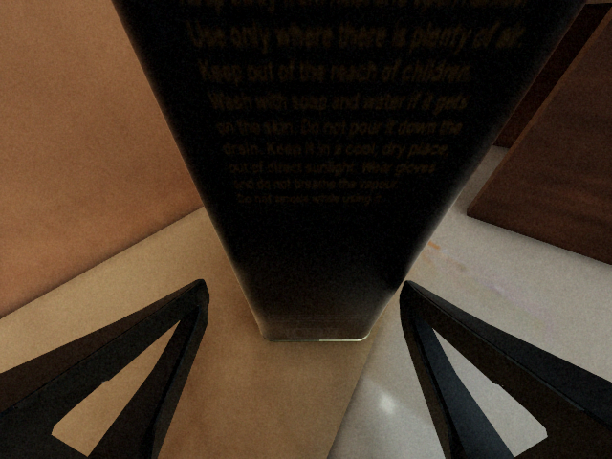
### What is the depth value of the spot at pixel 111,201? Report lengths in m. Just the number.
0.184

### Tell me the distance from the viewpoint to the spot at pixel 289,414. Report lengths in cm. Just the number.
11.5

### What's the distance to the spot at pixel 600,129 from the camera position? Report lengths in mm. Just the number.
158

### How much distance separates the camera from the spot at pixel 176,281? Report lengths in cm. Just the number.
17.7

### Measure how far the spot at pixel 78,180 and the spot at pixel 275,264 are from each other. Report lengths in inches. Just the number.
8.0

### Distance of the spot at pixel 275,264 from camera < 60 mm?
No

